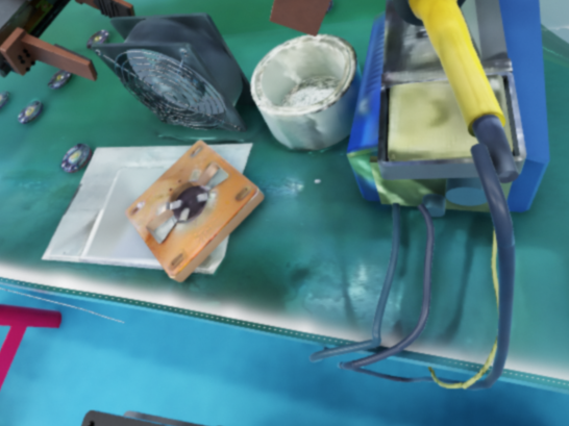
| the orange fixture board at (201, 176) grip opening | 108 mm |
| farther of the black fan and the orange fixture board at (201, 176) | the orange fixture board |
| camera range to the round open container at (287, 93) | 418 mm |
